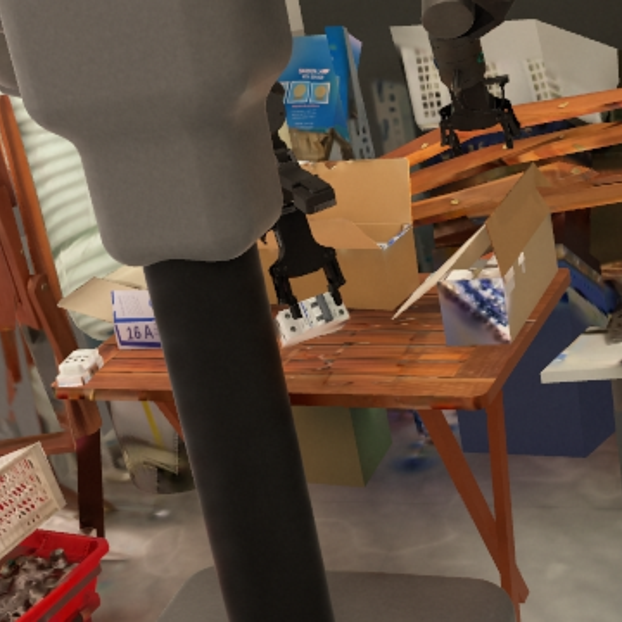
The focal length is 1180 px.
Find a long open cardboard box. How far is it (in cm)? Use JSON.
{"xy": [527, 223], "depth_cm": 158.4}
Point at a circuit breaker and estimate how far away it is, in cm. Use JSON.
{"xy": [325, 320], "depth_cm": 157.2}
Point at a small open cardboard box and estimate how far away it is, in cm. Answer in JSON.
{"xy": [135, 327], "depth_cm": 177.3}
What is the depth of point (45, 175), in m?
2.254
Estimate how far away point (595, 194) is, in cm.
194.9
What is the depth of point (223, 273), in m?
1.252
